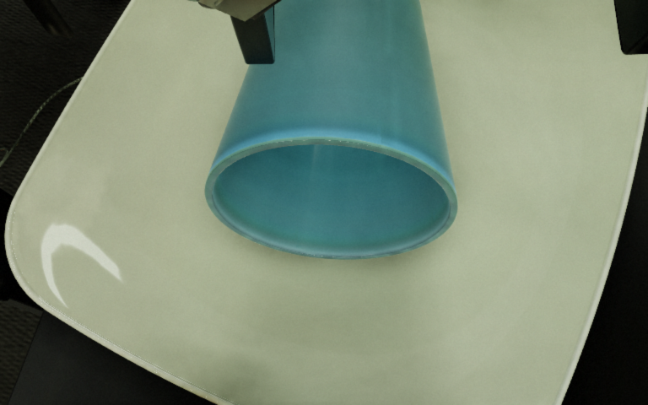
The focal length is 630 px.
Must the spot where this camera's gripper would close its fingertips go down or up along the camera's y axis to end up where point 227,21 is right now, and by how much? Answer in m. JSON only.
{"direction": "up", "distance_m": 0.036}

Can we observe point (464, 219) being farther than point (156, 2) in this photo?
No

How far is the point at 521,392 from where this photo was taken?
20.1cm

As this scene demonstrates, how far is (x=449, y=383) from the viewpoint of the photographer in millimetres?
208

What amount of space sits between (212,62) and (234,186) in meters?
0.075

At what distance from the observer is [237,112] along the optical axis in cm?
18.7

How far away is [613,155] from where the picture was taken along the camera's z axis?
22.9cm

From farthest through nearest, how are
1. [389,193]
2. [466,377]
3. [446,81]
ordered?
[446,81] → [389,193] → [466,377]

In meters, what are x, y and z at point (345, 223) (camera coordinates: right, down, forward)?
(0.008, 0.008, 0.232)

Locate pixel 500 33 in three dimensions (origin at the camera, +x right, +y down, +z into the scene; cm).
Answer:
(7.2, -6.9, 25.7)

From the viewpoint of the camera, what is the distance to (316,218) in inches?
9.16

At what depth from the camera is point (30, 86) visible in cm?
114.1

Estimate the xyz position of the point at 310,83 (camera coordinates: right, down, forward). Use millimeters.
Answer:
(-4, -33, 175)

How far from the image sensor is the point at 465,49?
10.15 inches

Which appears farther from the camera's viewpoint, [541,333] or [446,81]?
[446,81]

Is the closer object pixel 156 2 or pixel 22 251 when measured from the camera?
pixel 22 251

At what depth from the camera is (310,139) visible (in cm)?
16.2

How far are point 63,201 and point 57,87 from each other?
1001 mm

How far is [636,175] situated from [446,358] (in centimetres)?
10.3

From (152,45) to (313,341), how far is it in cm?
13.9

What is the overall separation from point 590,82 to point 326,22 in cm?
11.4

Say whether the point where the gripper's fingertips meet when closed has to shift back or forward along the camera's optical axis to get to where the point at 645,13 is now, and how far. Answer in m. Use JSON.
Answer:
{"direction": "back", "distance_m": 0.025}

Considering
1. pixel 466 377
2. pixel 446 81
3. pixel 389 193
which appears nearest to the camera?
pixel 466 377

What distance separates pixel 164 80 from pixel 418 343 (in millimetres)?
146

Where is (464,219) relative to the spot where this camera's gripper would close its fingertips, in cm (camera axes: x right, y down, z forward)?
(2.2, 4.7, 6.5)

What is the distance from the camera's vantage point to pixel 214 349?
0.217 m

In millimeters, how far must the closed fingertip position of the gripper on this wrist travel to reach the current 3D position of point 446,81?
88
